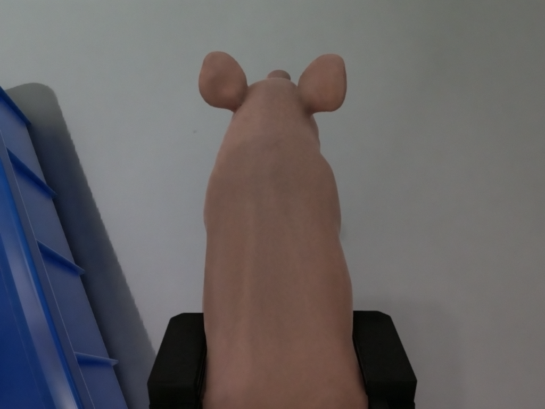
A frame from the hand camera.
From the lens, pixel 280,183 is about 8 cm away.
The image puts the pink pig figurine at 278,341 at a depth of 7 cm.
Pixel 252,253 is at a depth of 7 cm.
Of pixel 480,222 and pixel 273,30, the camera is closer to pixel 480,222.
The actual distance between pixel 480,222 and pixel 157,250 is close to 17 cm.
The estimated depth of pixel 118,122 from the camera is 25 cm.
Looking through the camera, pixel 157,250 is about 22 cm away.
